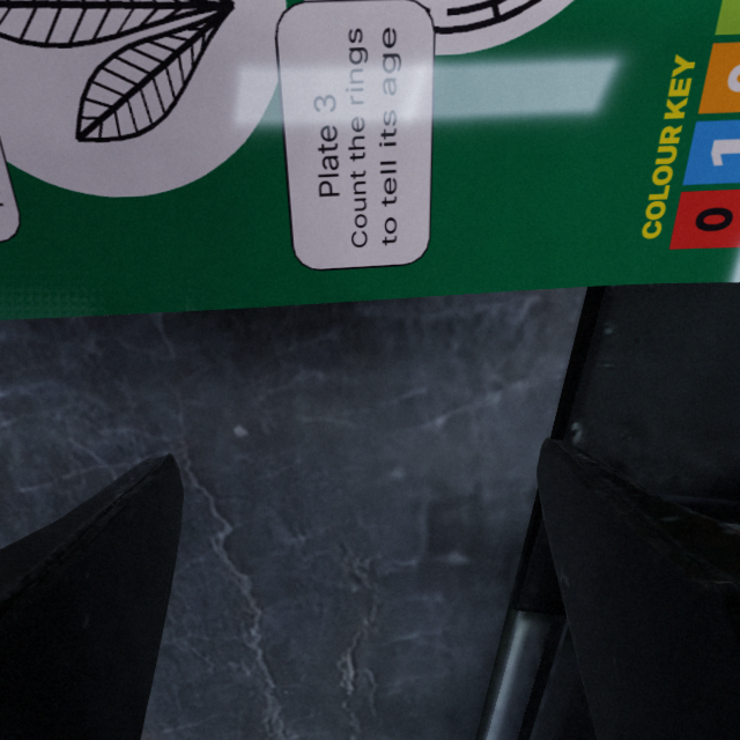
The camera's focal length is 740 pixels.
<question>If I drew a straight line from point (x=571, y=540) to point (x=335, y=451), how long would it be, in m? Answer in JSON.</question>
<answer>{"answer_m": 0.073}</answer>
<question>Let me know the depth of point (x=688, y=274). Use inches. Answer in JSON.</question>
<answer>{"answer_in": 4.7}</answer>
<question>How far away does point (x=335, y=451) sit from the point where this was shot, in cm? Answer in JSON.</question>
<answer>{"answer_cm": 18.5}</answer>
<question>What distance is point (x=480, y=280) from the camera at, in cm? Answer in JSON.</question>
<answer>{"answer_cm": 11.8}</answer>
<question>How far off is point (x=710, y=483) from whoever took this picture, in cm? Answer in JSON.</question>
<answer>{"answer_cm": 19.1}</answer>
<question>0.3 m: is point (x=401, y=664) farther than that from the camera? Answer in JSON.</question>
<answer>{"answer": false}</answer>
